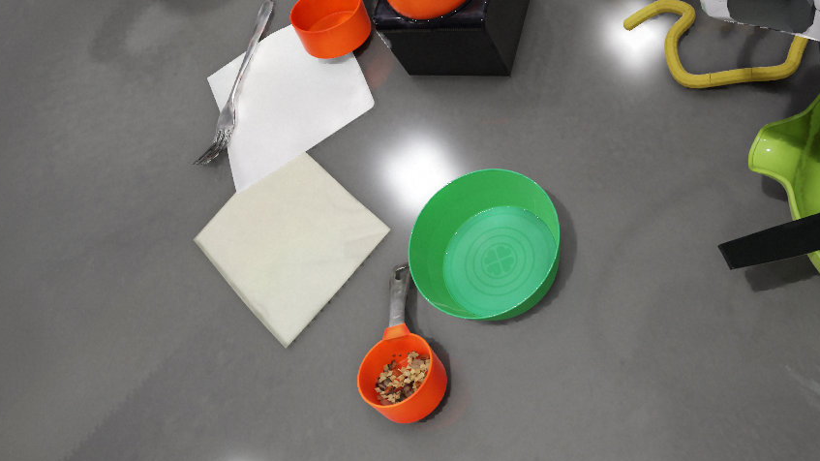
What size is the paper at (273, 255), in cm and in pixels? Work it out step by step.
Real size ≈ 13.7 cm
Edges: (238, 295), (339, 184)
Size in pixels = √((339 − 238)² + (295 − 184)²) = 150 px
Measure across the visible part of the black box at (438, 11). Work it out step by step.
Real size ≈ 13.6 cm
Edges: (374, 11), (527, 11)
Size in pixels = 527 − 374 = 153 px
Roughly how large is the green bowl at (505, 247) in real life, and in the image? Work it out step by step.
Real size ≈ 11.7 cm
Edges: (408, 244), (560, 244)
Size in pixels = 560 − 408 = 152 px
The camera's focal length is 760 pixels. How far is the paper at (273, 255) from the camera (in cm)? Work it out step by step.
Depth = focal length × real size / size in pixels = 760 × 13.7 / 150 = 69.4 cm
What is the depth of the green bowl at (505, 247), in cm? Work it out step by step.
Depth = focal length × real size / size in pixels = 760 × 11.7 / 152 = 58.5 cm
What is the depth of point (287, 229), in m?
0.698
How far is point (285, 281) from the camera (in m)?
0.678
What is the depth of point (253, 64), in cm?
79.3
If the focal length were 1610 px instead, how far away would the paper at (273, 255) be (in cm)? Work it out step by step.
Depth = focal length × real size / size in pixels = 1610 × 13.7 / 150 = 147.0 cm
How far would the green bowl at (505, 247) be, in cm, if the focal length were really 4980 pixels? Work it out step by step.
Depth = focal length × real size / size in pixels = 4980 × 11.7 / 152 = 383.3 cm
